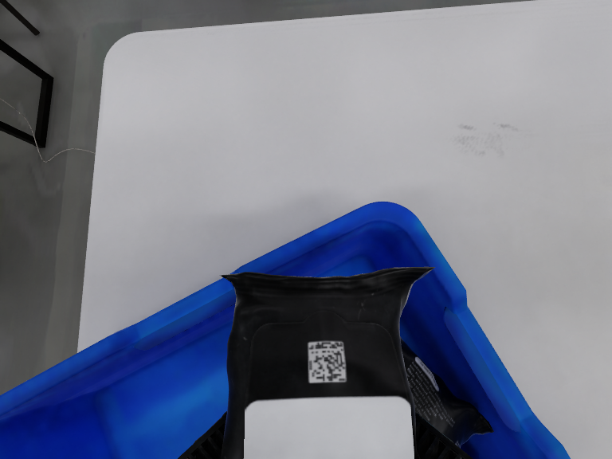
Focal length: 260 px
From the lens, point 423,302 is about 18.5 cm away.
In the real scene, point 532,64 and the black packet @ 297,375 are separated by 35.8 cm, point to point.
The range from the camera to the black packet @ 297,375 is 8.9 cm.
